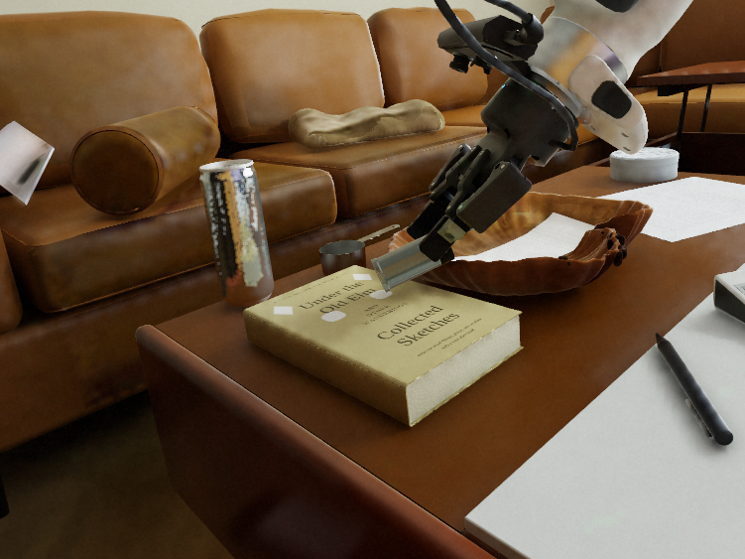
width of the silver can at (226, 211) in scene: 6cm.
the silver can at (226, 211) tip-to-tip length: 15cm.
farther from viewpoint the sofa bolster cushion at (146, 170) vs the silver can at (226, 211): The sofa bolster cushion.
